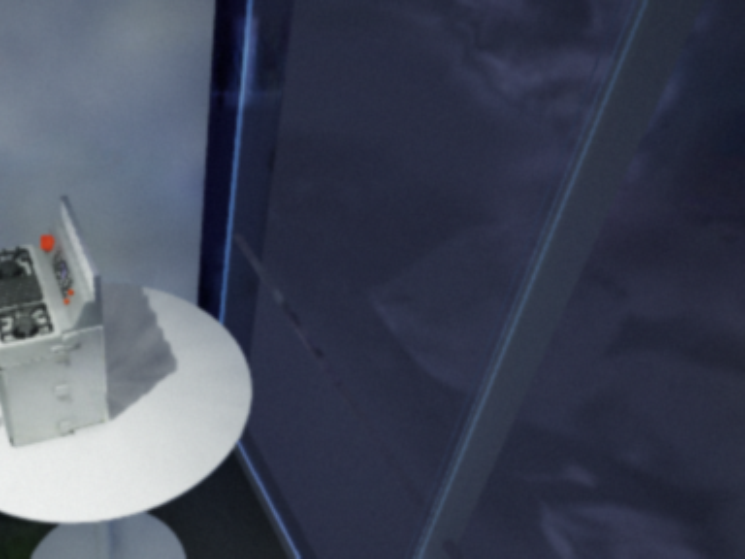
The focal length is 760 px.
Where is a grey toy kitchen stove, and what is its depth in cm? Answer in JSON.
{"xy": [59, 336], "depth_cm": 181.8}
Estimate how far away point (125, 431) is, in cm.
207.3
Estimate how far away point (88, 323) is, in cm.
184.3
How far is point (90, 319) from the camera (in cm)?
183.8
